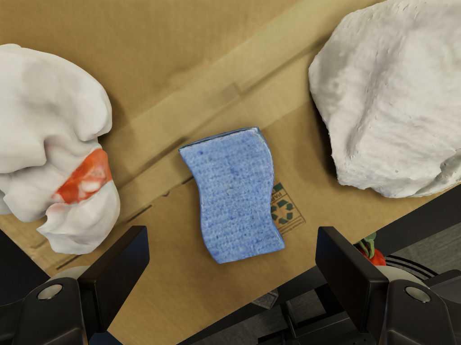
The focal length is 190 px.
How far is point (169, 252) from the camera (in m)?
0.20
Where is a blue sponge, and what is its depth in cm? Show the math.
Position in the image: (245, 156)
Endpoints: (220, 133), (253, 256)
Apparent size = √((253 - 220)² + (256 - 133)²) = 127 px
Actual size ≈ 11.1 cm
Distance = focal length · actual size / apparent size = 190 · 11.1 / 127 = 16.6 cm
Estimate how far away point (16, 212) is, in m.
0.13
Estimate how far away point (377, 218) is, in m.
0.19
